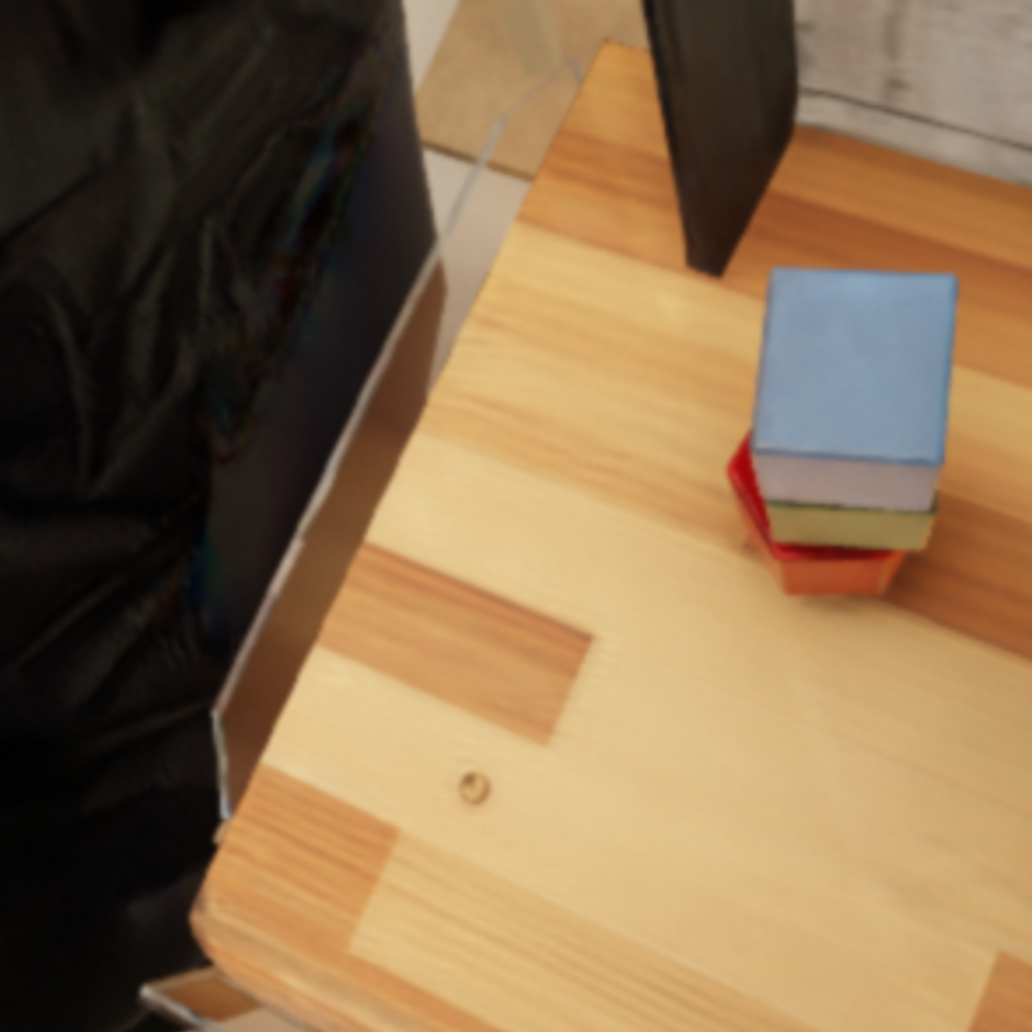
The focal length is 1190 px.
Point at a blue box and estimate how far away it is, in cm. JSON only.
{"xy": [876, 390], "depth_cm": 17.6}
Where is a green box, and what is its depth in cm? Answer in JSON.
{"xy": [809, 526], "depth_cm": 21.7}
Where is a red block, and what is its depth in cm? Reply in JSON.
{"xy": [788, 561], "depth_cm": 23.4}
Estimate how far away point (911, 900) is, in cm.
25.4
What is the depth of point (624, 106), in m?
0.307
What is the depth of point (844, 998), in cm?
25.2
